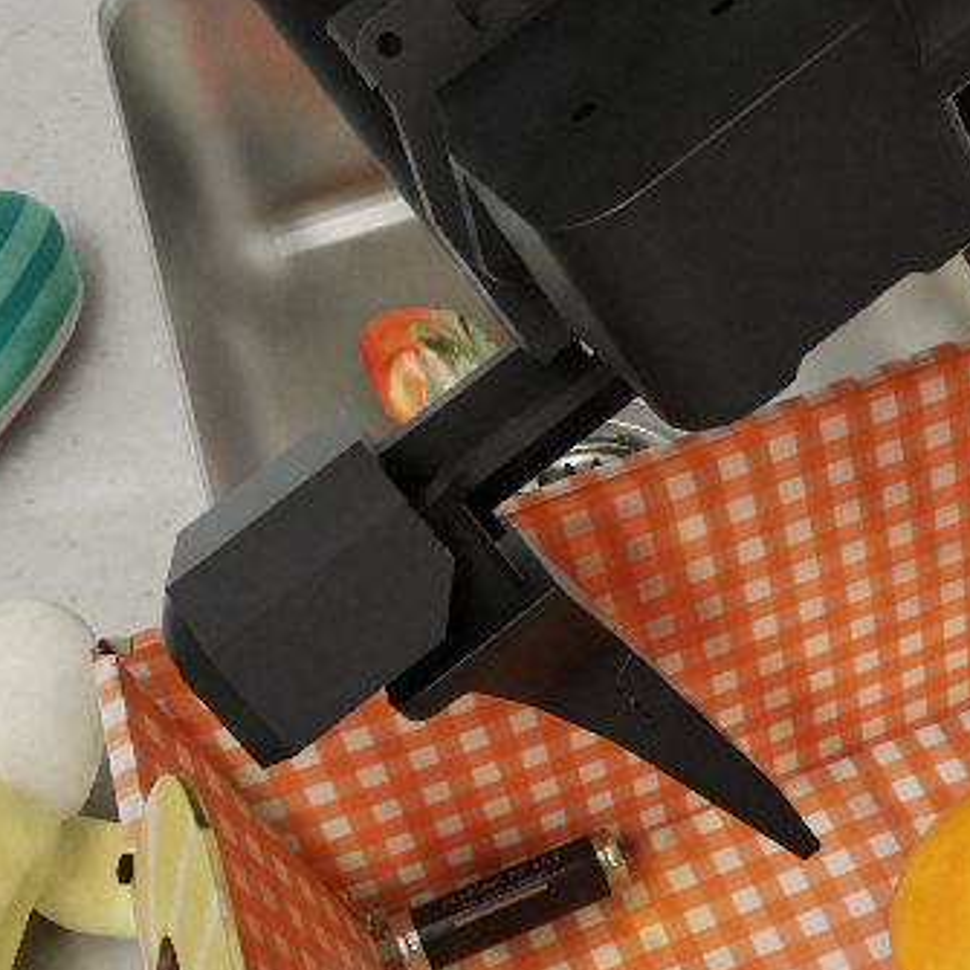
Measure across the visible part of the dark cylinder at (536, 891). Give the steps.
Real size ~ 4.9 cm
Edges: (399, 950), (622, 855)
Size in pixels = sqrt((622 - 399)**2 + (950 - 855)**2) = 242 px
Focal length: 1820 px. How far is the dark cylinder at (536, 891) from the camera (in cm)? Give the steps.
Depth = focal length * real size / size in pixels = 1820 * 4.9 / 242 = 36.9 cm
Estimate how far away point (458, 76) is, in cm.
23.1
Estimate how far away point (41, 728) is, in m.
0.377
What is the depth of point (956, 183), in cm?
20.4
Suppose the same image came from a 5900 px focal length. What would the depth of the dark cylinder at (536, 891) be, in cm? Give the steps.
Depth = focal length * real size / size in pixels = 5900 * 4.9 / 242 = 119.5 cm
